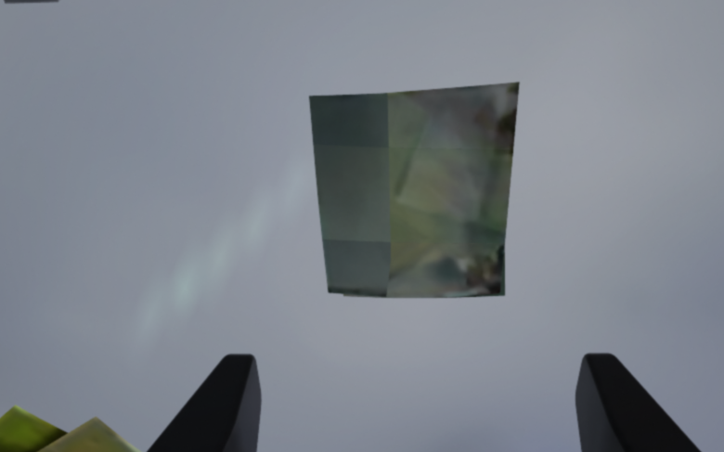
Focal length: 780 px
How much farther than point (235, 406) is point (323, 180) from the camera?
4.7cm.
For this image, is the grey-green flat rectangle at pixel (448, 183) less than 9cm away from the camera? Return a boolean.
False
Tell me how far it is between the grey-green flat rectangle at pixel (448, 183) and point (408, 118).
1.5cm.
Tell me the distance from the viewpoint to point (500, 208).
14.8cm.
